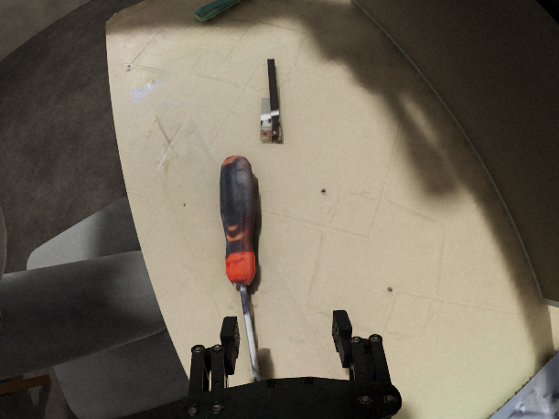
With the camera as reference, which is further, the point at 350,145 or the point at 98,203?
the point at 98,203

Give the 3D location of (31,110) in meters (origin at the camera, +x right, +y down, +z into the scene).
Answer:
(-1.225, -0.498, 1.052)

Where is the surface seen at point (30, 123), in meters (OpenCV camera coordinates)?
(-1.188, -0.419, 1.027)

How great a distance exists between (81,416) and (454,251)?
2.612 ft

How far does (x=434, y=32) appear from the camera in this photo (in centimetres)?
21.4

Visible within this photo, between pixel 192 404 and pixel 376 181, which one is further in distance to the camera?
pixel 376 181

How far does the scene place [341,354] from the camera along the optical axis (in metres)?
0.142

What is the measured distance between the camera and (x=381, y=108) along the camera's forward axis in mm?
283

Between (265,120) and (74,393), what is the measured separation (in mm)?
720

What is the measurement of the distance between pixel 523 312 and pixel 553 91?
22.1 centimetres

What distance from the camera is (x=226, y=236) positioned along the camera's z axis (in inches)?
8.87

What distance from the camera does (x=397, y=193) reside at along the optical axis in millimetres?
256

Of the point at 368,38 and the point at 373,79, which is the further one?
the point at 368,38

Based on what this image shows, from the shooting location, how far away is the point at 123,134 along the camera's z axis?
0.276m

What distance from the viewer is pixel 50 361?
12.71 inches

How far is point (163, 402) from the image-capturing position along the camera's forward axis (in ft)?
1.634

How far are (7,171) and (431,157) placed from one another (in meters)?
1.564
